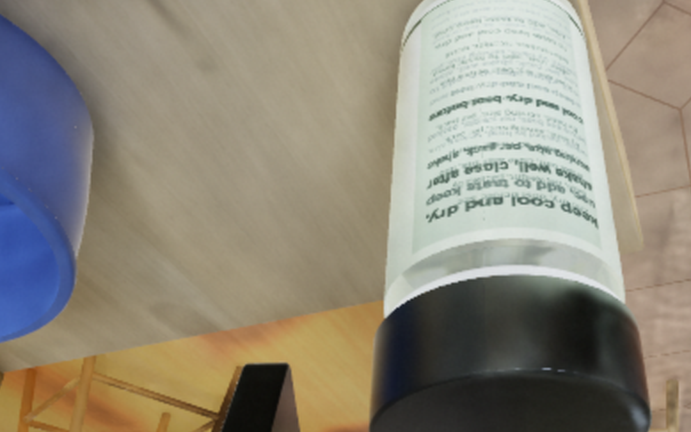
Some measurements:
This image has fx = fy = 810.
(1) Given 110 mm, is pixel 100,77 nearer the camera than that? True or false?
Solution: false
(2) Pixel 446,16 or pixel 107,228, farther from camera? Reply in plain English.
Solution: Looks like pixel 107,228.
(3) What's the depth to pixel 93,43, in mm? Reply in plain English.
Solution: Its depth is about 223 mm.
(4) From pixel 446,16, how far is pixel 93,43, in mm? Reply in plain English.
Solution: It comes to 96 mm.
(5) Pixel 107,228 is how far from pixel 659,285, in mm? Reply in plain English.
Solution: It's about 1835 mm.
